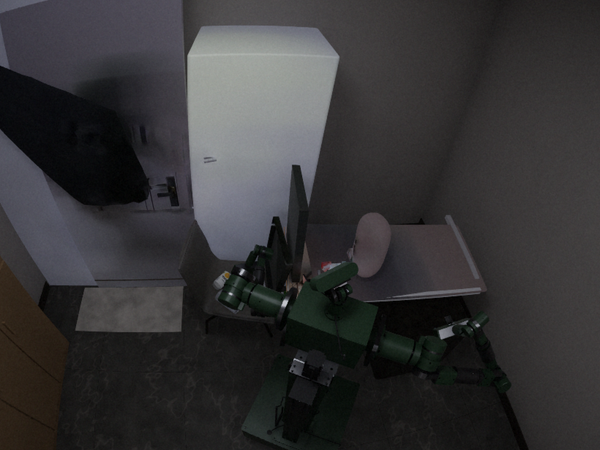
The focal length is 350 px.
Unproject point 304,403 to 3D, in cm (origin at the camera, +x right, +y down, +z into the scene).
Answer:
(1.0, 59.7, 106.8)

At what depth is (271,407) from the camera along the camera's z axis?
1728 mm

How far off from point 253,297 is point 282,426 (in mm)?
916

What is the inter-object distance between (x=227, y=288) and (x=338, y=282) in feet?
1.43

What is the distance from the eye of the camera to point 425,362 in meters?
1.08

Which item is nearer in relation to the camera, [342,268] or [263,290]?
[342,268]

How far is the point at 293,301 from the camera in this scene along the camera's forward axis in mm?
1207

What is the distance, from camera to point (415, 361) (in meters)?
1.09

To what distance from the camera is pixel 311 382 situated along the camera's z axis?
1080 millimetres

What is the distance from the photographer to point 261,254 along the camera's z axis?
1.79 m

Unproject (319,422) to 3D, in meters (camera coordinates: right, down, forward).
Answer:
(0.091, 1.066, 1.683)

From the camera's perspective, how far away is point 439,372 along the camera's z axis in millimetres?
1099

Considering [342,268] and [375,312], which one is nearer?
[342,268]

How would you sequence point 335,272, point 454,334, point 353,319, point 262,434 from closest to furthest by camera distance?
point 335,272 < point 353,319 < point 454,334 < point 262,434

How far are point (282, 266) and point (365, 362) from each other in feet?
2.83

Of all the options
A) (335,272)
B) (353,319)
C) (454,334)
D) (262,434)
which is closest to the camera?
(335,272)

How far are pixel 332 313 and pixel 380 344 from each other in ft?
0.64

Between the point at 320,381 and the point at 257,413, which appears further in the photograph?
the point at 257,413

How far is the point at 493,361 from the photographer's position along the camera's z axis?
117.3 centimetres

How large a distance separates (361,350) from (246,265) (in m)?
0.94

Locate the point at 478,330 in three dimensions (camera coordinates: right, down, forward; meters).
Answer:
(0.625, 0.381, 1.092)

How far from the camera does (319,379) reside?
1.08 m

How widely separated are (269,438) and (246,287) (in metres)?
0.97
